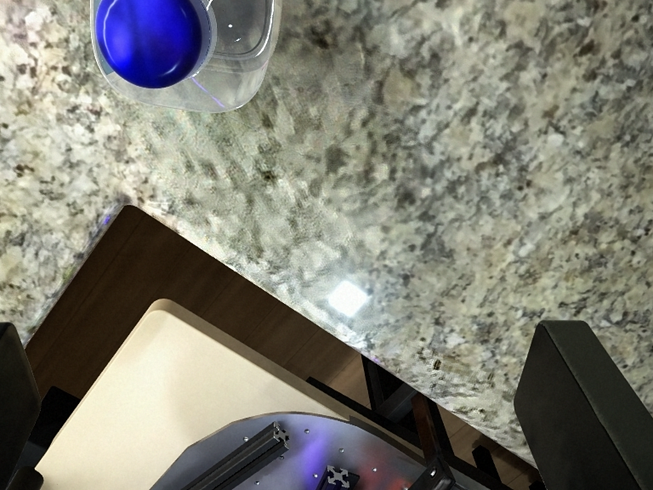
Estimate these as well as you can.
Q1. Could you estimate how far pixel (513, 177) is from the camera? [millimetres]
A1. about 359 millimeters

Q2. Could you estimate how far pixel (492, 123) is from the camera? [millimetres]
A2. about 344 millimeters

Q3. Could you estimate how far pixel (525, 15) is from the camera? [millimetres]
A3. about 319 millimeters

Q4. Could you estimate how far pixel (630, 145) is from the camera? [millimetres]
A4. about 354 millimeters

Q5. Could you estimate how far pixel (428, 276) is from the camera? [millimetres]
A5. about 386 millimeters

